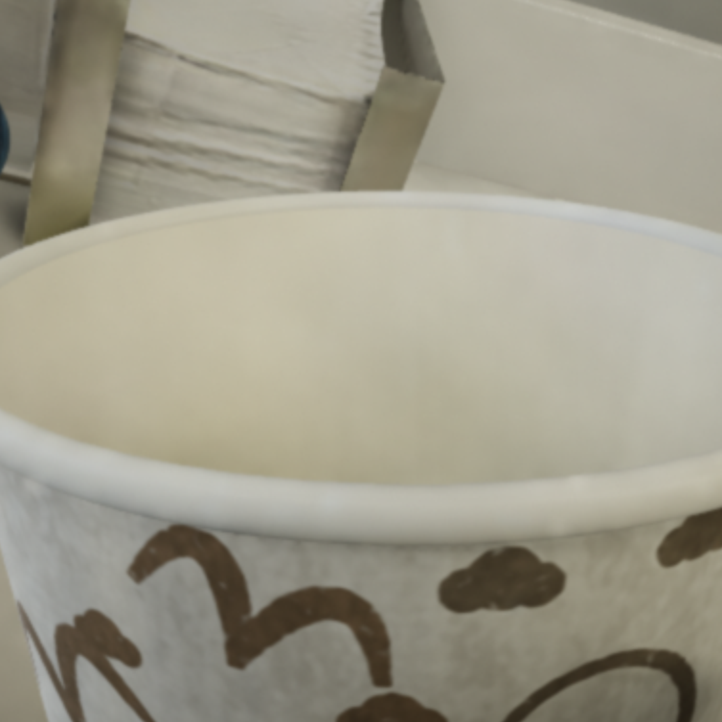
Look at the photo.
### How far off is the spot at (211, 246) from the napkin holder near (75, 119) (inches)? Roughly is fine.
10 inches

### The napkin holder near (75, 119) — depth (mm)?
363 millimetres

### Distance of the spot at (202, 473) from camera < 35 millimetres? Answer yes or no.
no

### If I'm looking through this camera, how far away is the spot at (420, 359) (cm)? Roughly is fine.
15 centimetres

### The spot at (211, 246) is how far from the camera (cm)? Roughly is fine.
14 centimetres

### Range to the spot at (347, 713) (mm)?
73 millimetres

